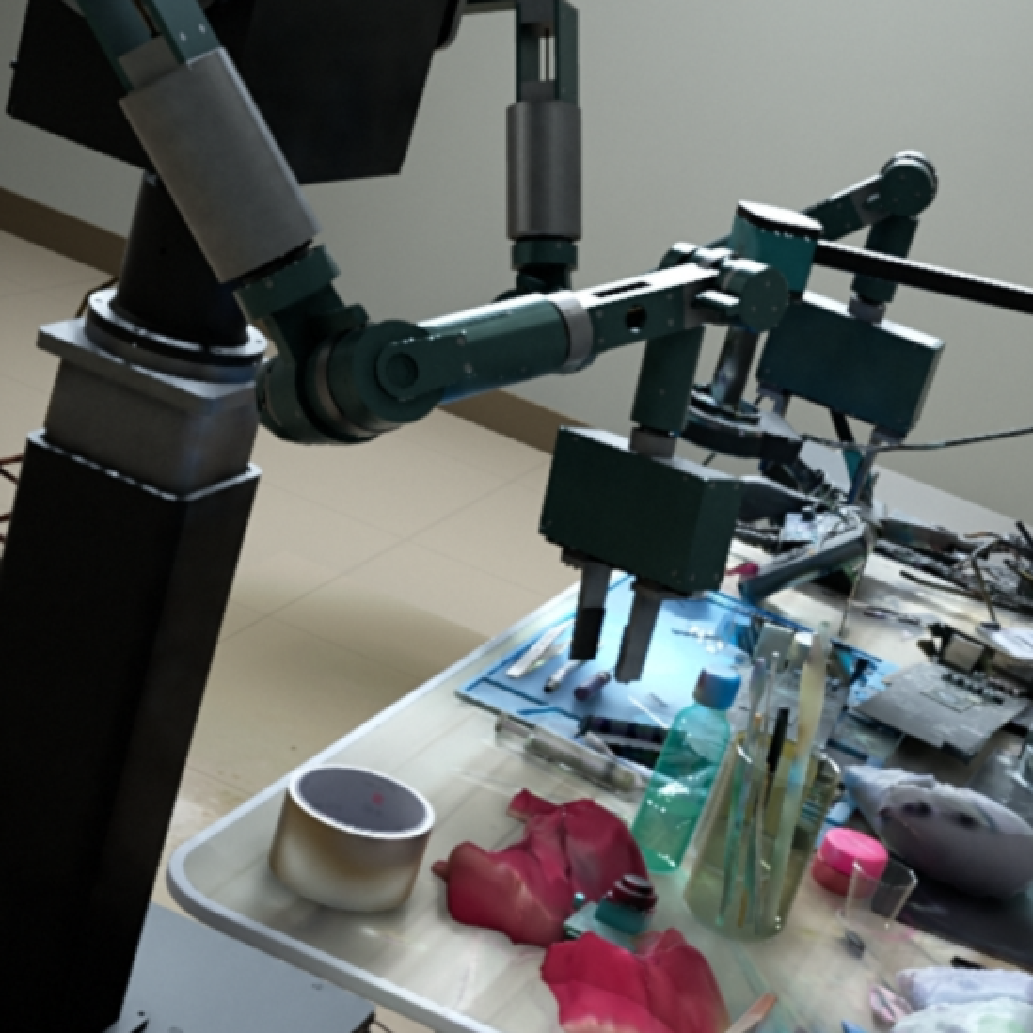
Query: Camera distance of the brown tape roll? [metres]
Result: It's about 1.22 metres away.
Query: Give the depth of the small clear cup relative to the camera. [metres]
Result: 1.42 metres from the camera.
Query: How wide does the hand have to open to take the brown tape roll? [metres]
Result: The brown tape roll: about 0.09 metres.
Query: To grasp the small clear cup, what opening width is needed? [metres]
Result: Something like 0.04 metres.
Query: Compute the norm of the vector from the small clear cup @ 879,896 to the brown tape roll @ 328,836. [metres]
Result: Straight line: 0.39 metres.
